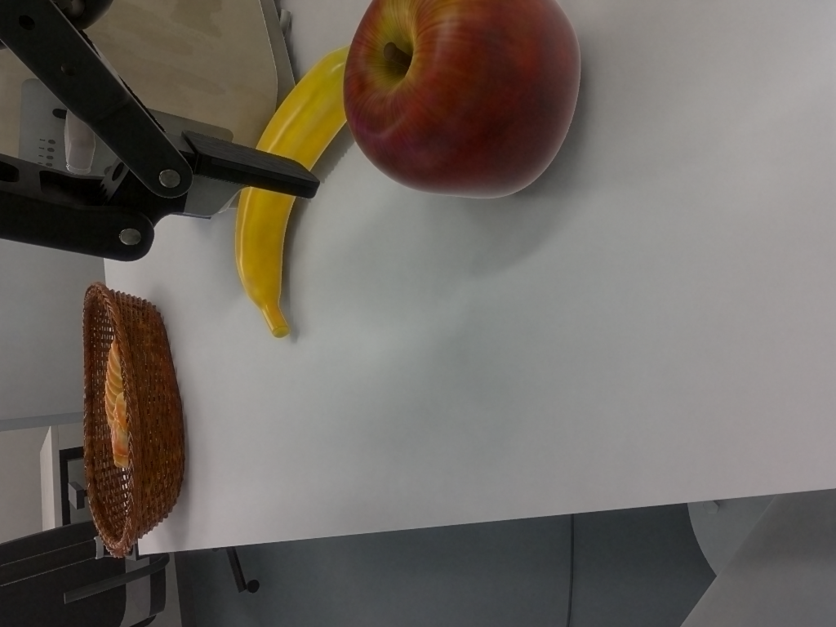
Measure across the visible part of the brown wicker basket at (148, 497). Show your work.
True size ≈ 29.4 cm
Edges: (133, 295), (135, 543)
Apparent size = sqrt((135 - 133)^2 + (543 - 295)^2) = 248 px
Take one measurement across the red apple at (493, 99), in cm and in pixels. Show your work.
True size ≈ 8.1 cm
Edges: (342, 99), (577, 99)
Apparent size = 577 - 342 = 235 px
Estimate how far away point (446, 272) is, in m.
0.225
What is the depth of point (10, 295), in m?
1.290
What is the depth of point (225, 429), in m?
0.441
